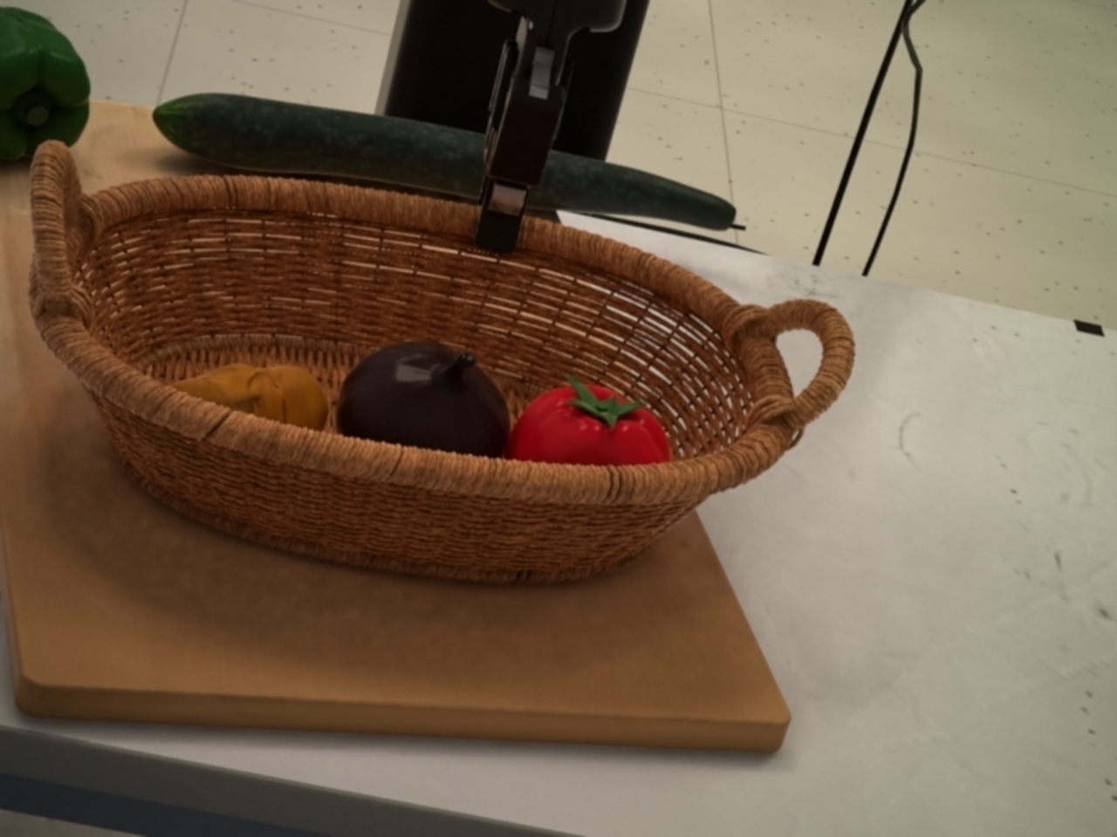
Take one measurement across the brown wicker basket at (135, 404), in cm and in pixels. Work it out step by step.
Actual size ~ 36.2 cm
Edges: (34, 322), (795, 446)
Size in the image = sqrt((795 - 34)**2 + (446 - 322)**2) = 771 px
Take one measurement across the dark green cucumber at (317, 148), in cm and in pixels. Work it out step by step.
Actual size ~ 3.9 cm
Edges: (314, 173), (324, 107)
Size in the image = sqrt((324 - 314)**2 + (173 - 107)**2) = 67 px
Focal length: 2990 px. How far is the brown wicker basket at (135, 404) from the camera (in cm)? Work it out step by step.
Distance = focal length * actual size / size in the image = 2990 * 36.2 / 771 = 140.4 cm
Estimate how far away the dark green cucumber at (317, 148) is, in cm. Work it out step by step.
Distance = focal length * actual size / size in the image = 2990 * 3.9 / 67 = 174.0 cm
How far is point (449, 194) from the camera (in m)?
1.775
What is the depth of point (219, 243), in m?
1.548
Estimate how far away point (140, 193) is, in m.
1.510
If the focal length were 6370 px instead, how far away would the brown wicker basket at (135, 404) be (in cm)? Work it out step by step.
Distance = focal length * actual size / size in the image = 6370 * 36.2 / 771 = 299.1 cm
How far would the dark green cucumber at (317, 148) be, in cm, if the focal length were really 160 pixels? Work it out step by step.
Distance = focal length * actual size / size in the image = 160 * 3.9 / 67 = 9.3 cm
